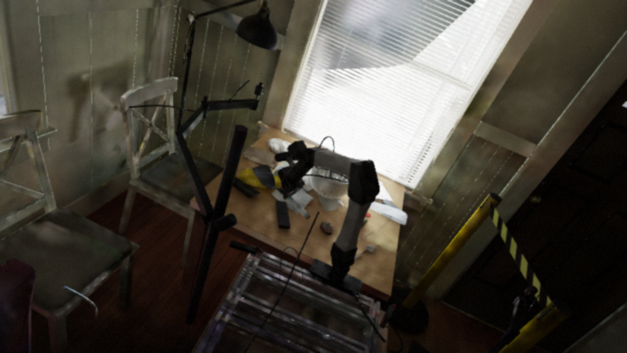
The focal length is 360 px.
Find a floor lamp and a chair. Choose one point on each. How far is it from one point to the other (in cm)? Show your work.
Floor lamp: pixel (249, 31), depth ≈ 177.2 cm
Chair: pixel (15, 125), depth ≈ 131.9 cm
Gap across the image ≈ 94.2 cm
Depth gap = 177.2 - 131.9 = 45.3 cm
Straight-line distance = √(gap across the image² + depth gap²) = √(94.2² + 45.3²) = 104.5 cm
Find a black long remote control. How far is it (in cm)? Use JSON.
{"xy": [283, 210], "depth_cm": 159.7}
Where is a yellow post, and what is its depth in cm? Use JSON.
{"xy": [406, 317], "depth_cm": 226.7}
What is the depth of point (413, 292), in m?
2.25
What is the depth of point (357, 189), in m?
1.13
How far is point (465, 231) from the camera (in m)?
1.93
